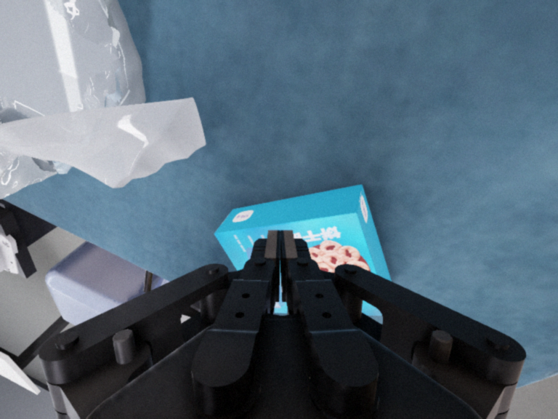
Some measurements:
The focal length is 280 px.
the point at (298, 224) z-depth (inches): 10
the point at (197, 413) camera depth (inches): 2
distance from camera to the point at (345, 284) (inches): 4
the point at (197, 413)–the point at (183, 317) distance (inches): 20
estimated depth of the point at (200, 395) (inches): 2
range to the point at (112, 279) (inches): 25
sensor-to-point at (183, 317) distance (inches): 20
depth reading for the point at (102, 358) (inches): 3
